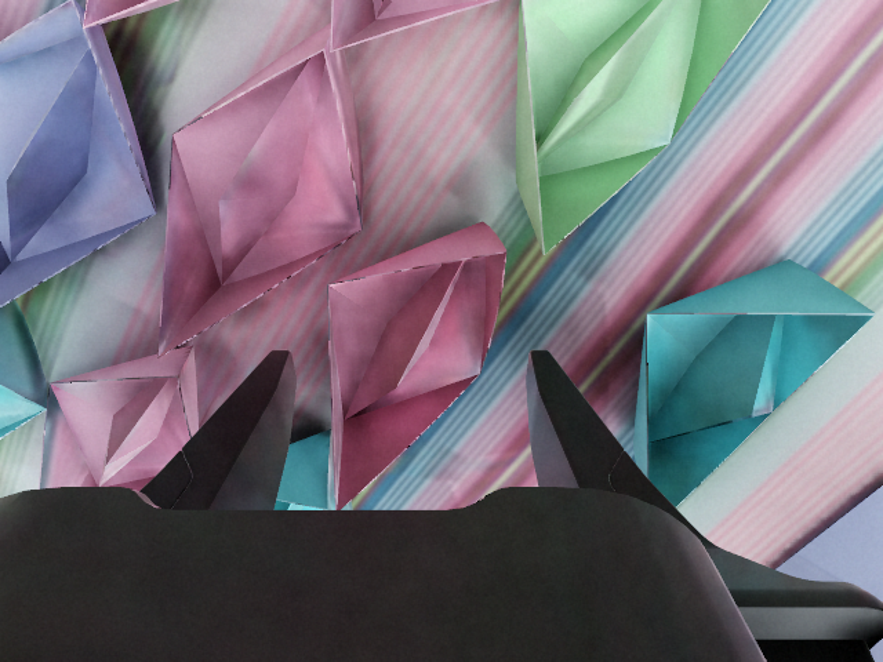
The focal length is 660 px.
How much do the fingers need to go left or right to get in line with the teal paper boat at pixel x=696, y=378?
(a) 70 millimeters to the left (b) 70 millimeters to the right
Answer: (b)
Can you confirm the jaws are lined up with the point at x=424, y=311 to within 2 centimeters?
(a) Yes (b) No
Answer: (a)
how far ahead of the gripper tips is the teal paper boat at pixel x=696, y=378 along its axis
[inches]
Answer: 0.3 inches.
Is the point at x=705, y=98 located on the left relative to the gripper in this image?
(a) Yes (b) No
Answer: (b)
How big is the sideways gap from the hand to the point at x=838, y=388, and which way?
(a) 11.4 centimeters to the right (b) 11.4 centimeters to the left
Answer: (a)
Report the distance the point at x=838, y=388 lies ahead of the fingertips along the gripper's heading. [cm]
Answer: 1.5 centimeters.
